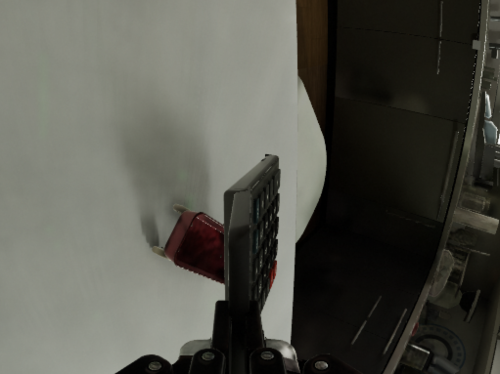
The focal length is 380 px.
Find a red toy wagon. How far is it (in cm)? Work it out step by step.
Pixel: (203, 249)
Edges: (187, 270), (208, 215)
Apparent size = √((208 - 187)² + (270 - 215)²) = 59 px
Real size ≈ 5.0 cm
Distance = focal length × real size / apparent size = 380 × 5.0 / 59 = 32.2 cm
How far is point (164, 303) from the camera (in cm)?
36.8
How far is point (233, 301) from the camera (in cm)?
15.1
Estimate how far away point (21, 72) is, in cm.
19.6
